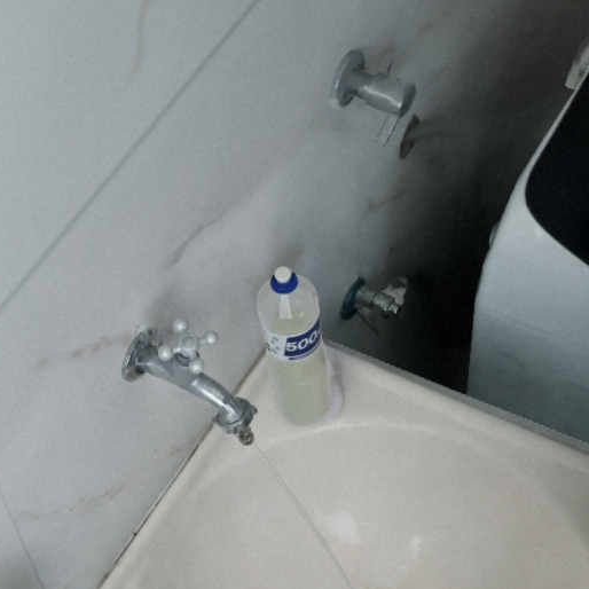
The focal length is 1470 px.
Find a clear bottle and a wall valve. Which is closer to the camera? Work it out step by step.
Clear bottle: pixel (293, 329), depth: about 139.4 cm
Wall valve: pixel (383, 300), depth: about 171.8 cm
Depths: 139.4 < 171.8
Closer to the camera: clear bottle
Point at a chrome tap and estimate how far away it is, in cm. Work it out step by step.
Pixel: (229, 413)
Edge pixels: (127, 349), (253, 417)
Apparent size = sqrt((253 - 127)^2 + (417 - 349)^2) = 143 px
True size: about 12.4 cm
Distance = focal length * true size / apparent size = 1470 * 12.4 / 143 = 127.5 cm
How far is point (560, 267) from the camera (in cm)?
154.6
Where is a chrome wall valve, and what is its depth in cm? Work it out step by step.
Pixel: (403, 92)
Edge pixels: (333, 76), (403, 117)
Apparent size = sqrt((403 - 333)^2 + (117 - 76)^2) = 81 px
True size: about 7.9 cm
Distance = focal length * true size / apparent size = 1470 * 7.9 / 81 = 143.4 cm
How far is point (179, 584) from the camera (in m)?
1.517
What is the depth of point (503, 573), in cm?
152.1
